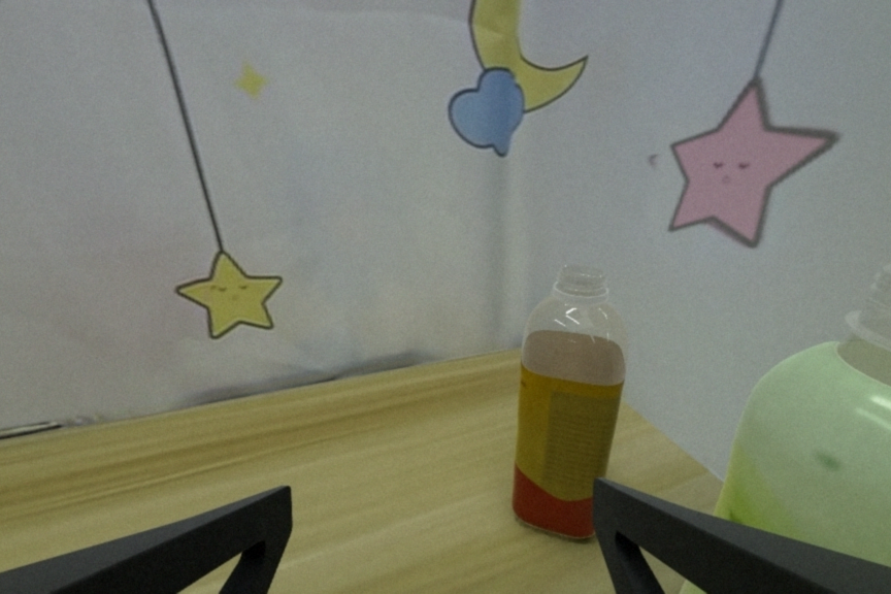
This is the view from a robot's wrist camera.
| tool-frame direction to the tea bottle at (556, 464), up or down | down |
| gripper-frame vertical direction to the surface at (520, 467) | down |
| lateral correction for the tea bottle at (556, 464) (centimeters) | right by 6.3 |
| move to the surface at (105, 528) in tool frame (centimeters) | left by 23.0, then down by 10.6, then forward by 12.8 |
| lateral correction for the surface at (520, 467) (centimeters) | right by 4.4 |
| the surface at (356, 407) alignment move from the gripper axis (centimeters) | left by 9.4, then down by 7.0 |
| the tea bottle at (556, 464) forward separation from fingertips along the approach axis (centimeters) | 10.2 |
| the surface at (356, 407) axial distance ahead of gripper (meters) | 0.244 |
